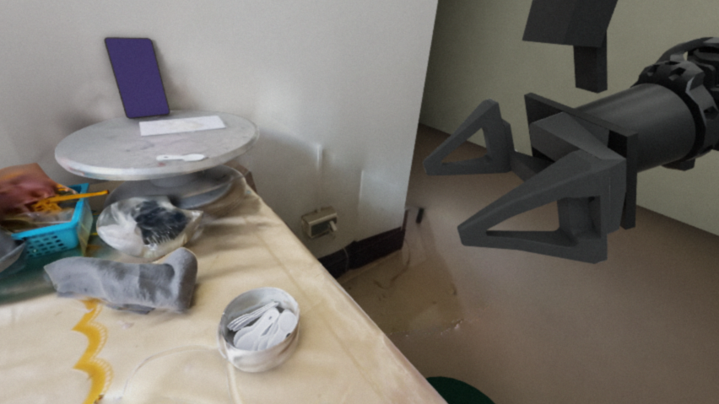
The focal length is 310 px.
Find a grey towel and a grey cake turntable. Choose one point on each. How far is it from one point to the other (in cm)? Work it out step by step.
Grey towel: pixel (137, 293), depth ≈ 41.3 cm
Grey cake turntable: pixel (220, 182), depth ≈ 68.5 cm
Offset across the image ≈ 13.9 cm
Depth offset = 68.5 - 41.3 = 27.2 cm
Distance = sqrt(offset across the image^2 + depth offset^2) = sqrt(13.9^2 + 27.2^2) = 30.5 cm
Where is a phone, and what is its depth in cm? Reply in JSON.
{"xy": [150, 89], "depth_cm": 69.4}
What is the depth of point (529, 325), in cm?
137.1
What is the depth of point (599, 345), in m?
1.311
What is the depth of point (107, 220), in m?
0.489
